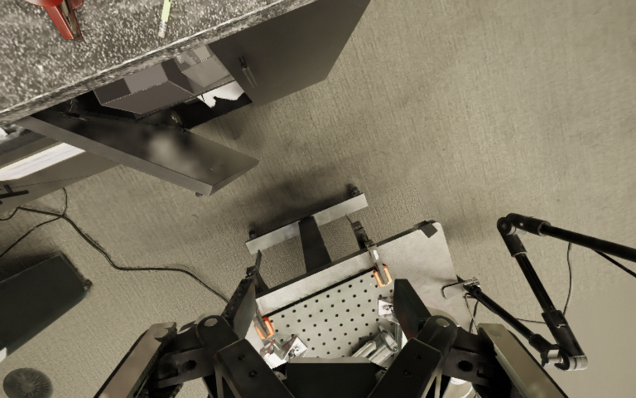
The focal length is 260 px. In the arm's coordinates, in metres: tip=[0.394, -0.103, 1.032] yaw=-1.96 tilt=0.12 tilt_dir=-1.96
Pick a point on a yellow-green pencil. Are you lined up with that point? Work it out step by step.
Yellow-green pencil: pixel (162, 24)
Spot straight below the gripper: (292, 164)
Gap right in the image ≈ -0.173 m
Gap up in the image ≈ 0.238 m
Image right, in the arm's axes = (cos(yaw), sin(yaw)) = (cos(-1.96), sin(-1.96)) = (-0.379, -0.925)
Image up, in the arm's axes = (-sin(yaw), cos(yaw)) = (0.925, -0.379)
Move = gap right × image right + gap up × image up = -0.173 × (-0.379, -0.925) + 0.238 × (0.925, -0.379) = (0.286, 0.070) m
Goal = tip + move = (0.394, -0.103) + (0.286, 0.070) = (0.680, -0.033) m
Distance to move = √(0.286² + 0.070²) = 0.294 m
Lined up (within 0.02 m)? 0.294 ≥ 0.02, so no
